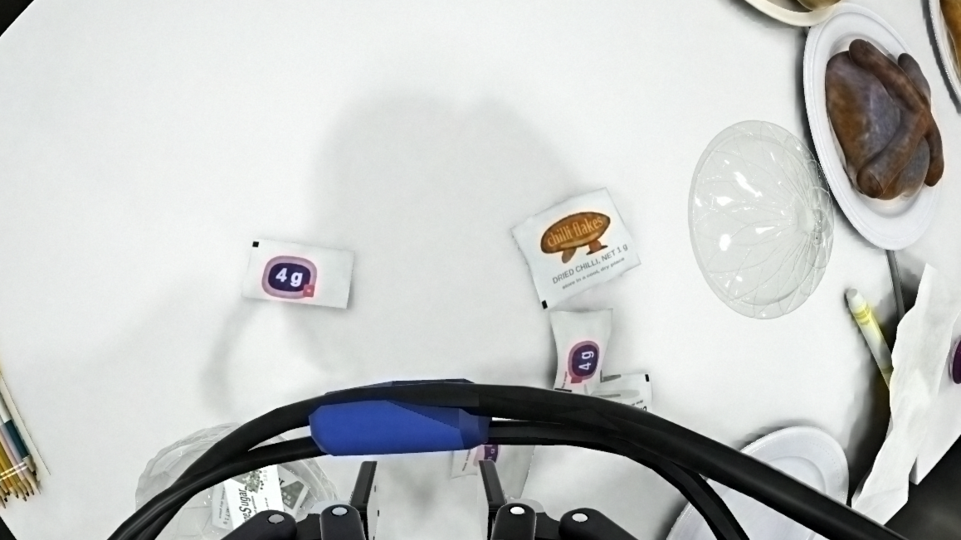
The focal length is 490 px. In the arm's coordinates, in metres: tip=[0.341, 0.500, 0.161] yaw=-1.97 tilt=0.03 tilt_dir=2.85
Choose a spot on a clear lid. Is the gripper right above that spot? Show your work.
Clear lid: at (770, 202)
Where the gripper would land: (428, 403)
Error right in the picture ≈ 0.189 m
Error up in the picture ≈ 0.122 m
Picture right, in the arm's axes = (cos(yaw), sin(yaw)) = (cos(-1.97), sin(-1.97)) = (-0.389, -0.921)
Picture up, in the arm's axes = (-sin(yaw), cos(yaw)) = (0.921, -0.389)
Move = error right × picture right + error up × picture up = 0.189 × (-0.389, -0.921) + 0.122 × (0.921, -0.389) = (0.039, -0.222) m
Goal = tip + move = (0.341, 0.500) + (0.039, -0.222) = (0.380, 0.278) m
Distance to move = √(0.039² + (-0.222)²) = 0.225 m
Lined up (within 0.02 m)? 0.225 ≥ 0.02, so no
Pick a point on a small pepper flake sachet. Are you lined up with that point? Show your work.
Small pepper flake sachet: at (583, 247)
Where the gripper would land: (428, 403)
Error right in the picture ≈ 0.084 m
Error up in the picture ≈ 0.090 m
Picture right, in the arm's axes = (cos(yaw), sin(yaw)) = (cos(-1.97), sin(-1.97)) = (-0.389, -0.921)
Picture up, in the arm's axes = (-sin(yaw), cos(yaw)) = (0.921, -0.389)
Move = error right × picture right + error up × picture up = 0.084 × (-0.389, -0.921) + 0.090 × (0.921, -0.389) = (0.050, -0.112) m
Goal = tip + move = (0.341, 0.500) + (0.050, -0.112) = (0.391, 0.388) m
Distance to move = √(0.050² + (-0.112)²) = 0.123 m
Lined up (within 0.02 m)? 0.123 ≥ 0.02, so no
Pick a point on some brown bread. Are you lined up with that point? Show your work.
Brown bread: at (861, 94)
Where the gripper would land: (428, 403)
Error right in the picture ≈ 0.288 m
Error up in the picture ≈ 0.212 m
Picture right, in the arm's axes = (cos(yaw), sin(yaw)) = (cos(-1.97), sin(-1.97)) = (-0.389, -0.921)
Picture up, in the arm's axes = (-sin(yaw), cos(yaw)) = (0.921, -0.389)
Move = error right × picture right + error up × picture up = 0.288 × (-0.389, -0.921) + 0.212 × (0.921, -0.389) = (0.083, -0.348) m
Goal = tip + move = (0.341, 0.500) + (0.083, -0.348) = (0.424, 0.152) m
Distance to move = √(0.083² + (-0.348)²) = 0.358 m
Lined up (within 0.02 m)? 0.358 ≥ 0.02, so no
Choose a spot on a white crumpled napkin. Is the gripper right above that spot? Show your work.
White crumpled napkin: at (917, 367)
Where the gripper would land: (428, 403)
Error right in the picture ≈ 0.403 m
Error up in the picture ≈ 0.018 m
Picture right, in the arm's axes = (cos(yaw), sin(yaw)) = (cos(-1.97), sin(-1.97)) = (-0.389, -0.921)
Picture up, in the arm's axes = (-sin(yaw), cos(yaw)) = (0.921, -0.389)
Move = error right × picture right + error up × picture up = 0.403 × (-0.389, -0.921) + 0.018 × (0.921, -0.389) = (-0.140, -0.378) m
Goal = tip + move = (0.341, 0.500) + (-0.140, -0.378) = (0.201, 0.122) m
Distance to move = √((-0.140)² + (-0.378)²) = 0.403 m
Lined up (within 0.02 m)? 0.403 ≥ 0.02, so no
